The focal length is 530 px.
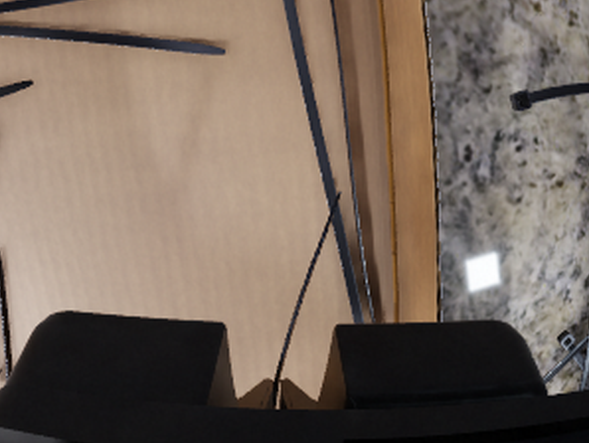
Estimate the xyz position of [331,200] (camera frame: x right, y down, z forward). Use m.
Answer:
(0.015, -0.008, 0.213)

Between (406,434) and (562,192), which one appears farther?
(562,192)

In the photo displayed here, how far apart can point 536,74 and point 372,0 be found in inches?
3.13

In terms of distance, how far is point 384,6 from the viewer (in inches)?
7.32

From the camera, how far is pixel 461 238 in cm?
22.6

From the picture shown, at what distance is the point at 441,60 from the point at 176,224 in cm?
12.8

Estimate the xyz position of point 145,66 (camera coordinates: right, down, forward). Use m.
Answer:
(-0.058, -0.060, 0.195)

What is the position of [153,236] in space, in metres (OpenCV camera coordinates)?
(-0.059, 0.007, 0.215)

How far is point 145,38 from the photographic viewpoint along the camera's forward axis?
189 mm

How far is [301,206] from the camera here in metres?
0.21

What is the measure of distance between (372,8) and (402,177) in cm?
6.7

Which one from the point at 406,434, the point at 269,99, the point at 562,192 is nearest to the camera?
the point at 406,434

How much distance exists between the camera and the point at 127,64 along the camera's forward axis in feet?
0.64

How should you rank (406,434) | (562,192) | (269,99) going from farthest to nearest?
(562,192), (269,99), (406,434)

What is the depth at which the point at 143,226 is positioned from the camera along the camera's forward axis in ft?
0.70

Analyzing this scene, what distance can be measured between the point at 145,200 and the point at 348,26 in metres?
0.11

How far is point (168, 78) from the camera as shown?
19.7 cm

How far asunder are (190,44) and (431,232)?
0.372ft

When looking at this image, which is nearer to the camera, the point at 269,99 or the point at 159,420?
the point at 159,420

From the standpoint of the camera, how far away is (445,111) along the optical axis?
209mm

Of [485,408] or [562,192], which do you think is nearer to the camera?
[485,408]

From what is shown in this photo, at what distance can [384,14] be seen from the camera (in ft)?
0.61
